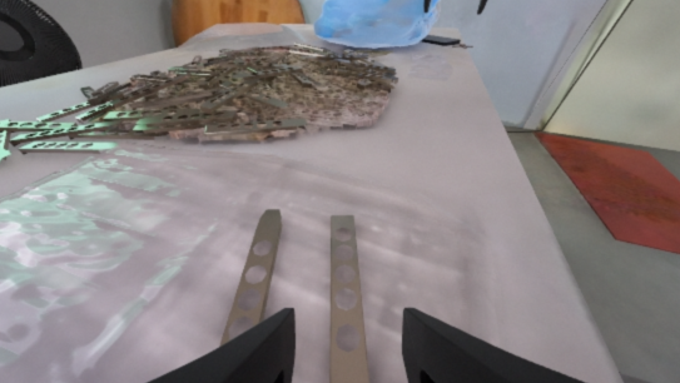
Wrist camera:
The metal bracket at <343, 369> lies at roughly 10.7 cm from the camera.
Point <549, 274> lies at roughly 15.8 cm from the camera.
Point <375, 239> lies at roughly 17.3 cm from the camera.
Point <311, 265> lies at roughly 15.6 cm from the camera.
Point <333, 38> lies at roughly 69.6 cm from the camera.
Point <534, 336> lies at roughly 13.1 cm from the camera.
